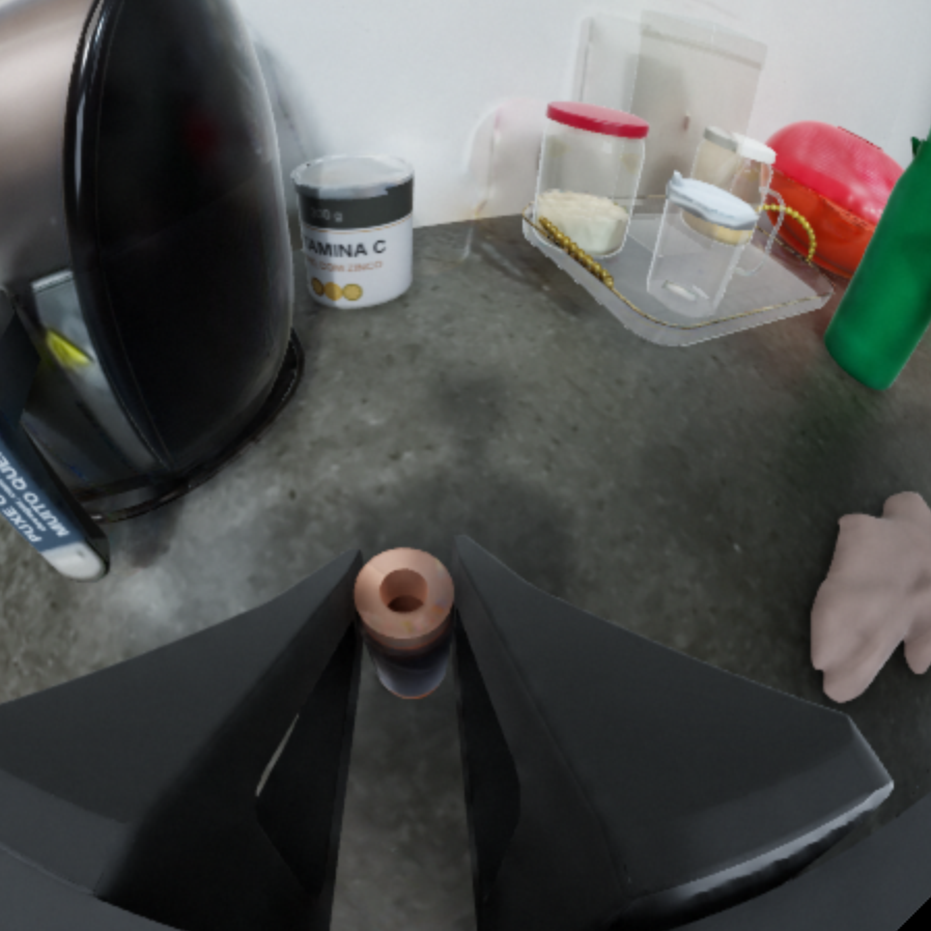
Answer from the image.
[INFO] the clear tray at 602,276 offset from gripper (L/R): 14.8 centimeters to the right
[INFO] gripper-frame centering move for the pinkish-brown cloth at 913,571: 31.4 centimeters to the right and 9.5 centimeters down
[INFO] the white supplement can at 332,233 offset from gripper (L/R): 6.4 centimeters to the left
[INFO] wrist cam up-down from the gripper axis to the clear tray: 4.9 centimeters up
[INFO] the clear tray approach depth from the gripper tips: 30.4 centimeters
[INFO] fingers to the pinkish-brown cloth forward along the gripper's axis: 6.5 centimeters
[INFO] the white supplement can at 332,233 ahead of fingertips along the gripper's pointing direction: 28.3 centimeters
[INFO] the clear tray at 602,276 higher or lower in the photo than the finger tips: higher
